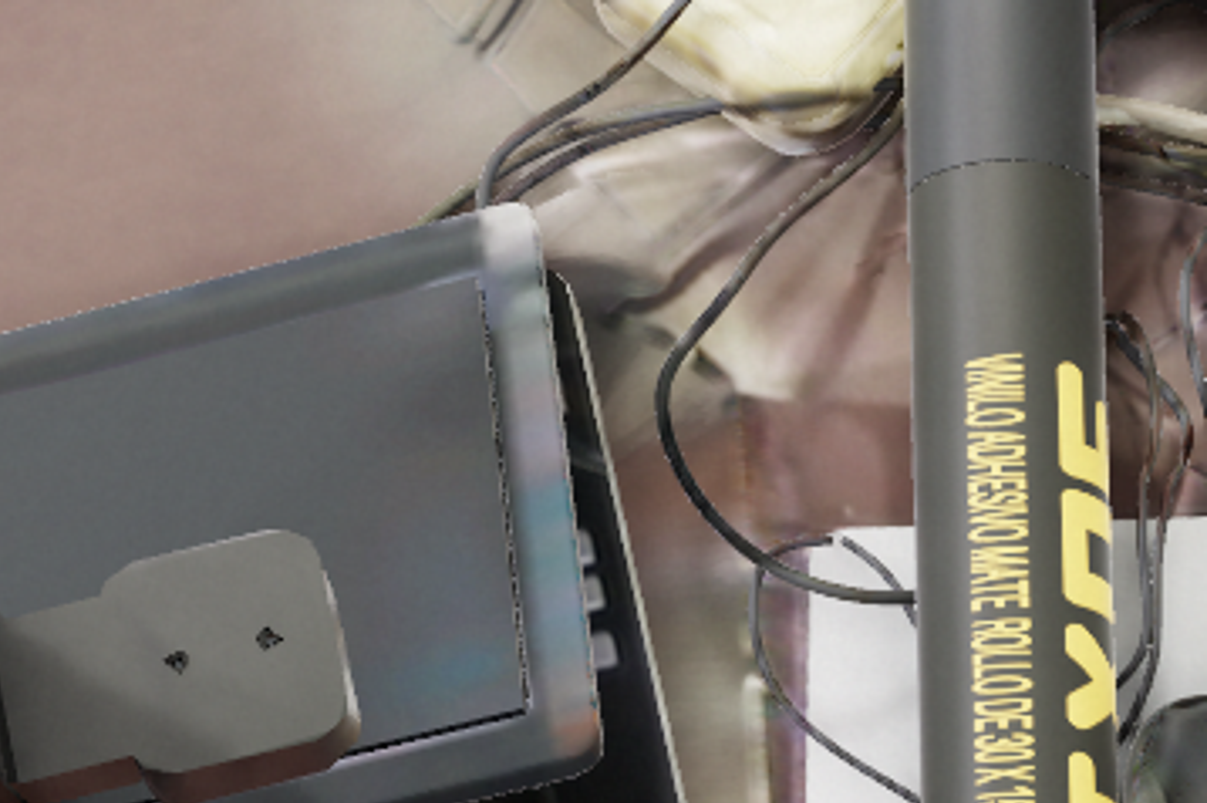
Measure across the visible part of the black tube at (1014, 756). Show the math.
Actual size ≈ 4.8 cm
Edge pixels: (920, 759), (1115, 754)
Apparent size = √((1115 − 920)² + (759 − 754)²) = 195 px
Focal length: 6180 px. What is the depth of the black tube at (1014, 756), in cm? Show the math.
Distance = focal length × actual size / apparent size = 6180 × 4.8 / 195 = 152.1 cm
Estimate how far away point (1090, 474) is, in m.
1.55
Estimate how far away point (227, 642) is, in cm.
129.8
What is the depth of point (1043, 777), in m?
1.52
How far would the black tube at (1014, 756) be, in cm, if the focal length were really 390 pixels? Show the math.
Distance = focal length × actual size / apparent size = 390 × 4.8 / 195 = 9.6 cm
